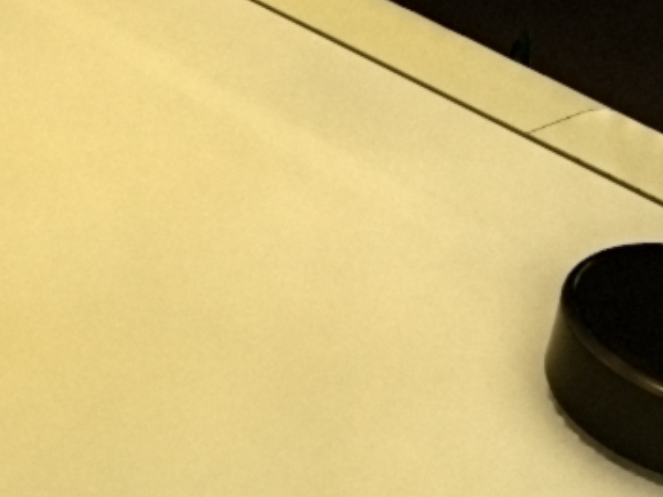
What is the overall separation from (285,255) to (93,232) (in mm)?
34

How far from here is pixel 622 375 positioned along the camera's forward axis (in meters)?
0.19

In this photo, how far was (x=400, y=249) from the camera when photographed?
0.25m

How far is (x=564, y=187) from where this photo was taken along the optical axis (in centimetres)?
27.7

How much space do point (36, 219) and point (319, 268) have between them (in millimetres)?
51

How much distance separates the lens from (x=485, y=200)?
267 mm

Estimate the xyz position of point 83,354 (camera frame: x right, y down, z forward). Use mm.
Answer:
(-38, 16, 209)

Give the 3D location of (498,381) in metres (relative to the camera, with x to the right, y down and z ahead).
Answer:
(0.027, 0.022, 0.216)

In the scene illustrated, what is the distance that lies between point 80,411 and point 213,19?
0.16 meters

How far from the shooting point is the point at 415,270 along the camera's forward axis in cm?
24.3

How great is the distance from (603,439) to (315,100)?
125 mm

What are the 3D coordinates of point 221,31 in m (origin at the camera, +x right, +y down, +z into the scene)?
(-0.026, -0.053, 0.325)

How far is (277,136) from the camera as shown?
282mm

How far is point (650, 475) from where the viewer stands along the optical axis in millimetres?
199

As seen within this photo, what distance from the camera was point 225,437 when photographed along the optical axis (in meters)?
0.20

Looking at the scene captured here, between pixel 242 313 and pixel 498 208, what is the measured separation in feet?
0.22

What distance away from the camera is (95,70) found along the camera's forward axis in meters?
0.30
